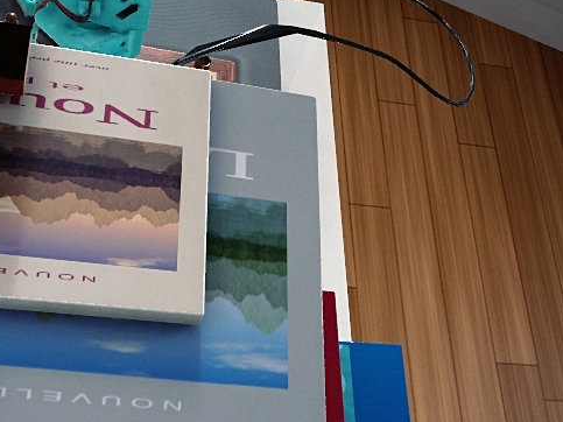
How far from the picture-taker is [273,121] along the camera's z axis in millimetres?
352

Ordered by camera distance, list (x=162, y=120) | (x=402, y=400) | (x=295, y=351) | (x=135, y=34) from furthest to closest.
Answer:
(x=135, y=34), (x=402, y=400), (x=162, y=120), (x=295, y=351)

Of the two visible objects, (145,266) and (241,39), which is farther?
(241,39)

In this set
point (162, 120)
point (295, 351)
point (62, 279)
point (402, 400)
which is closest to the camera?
point (62, 279)

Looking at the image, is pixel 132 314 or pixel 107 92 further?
pixel 107 92

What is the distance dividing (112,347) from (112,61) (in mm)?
116

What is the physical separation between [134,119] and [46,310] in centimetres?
8.2

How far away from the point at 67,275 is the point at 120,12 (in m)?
0.284

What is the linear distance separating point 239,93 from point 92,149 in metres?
0.074

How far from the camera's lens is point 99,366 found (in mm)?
282

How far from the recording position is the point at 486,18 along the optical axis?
2007 mm

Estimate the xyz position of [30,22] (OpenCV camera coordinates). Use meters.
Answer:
(-0.222, -0.167, 0.737)

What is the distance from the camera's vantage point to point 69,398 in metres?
0.275

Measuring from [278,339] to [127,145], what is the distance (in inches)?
3.63

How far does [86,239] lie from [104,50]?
27.0 cm

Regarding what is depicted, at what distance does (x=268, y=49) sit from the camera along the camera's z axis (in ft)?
2.614

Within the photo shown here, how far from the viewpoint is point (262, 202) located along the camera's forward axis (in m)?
0.332

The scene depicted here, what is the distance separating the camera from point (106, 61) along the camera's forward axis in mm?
331

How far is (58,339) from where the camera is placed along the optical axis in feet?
0.929

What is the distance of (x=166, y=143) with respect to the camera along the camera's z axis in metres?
0.320

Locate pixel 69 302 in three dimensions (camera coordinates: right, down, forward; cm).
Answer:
(-7.1, 3.1, 28.0)

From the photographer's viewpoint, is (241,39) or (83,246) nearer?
(83,246)

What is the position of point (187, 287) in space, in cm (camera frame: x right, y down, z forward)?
(-3.3, 2.7, 29.4)
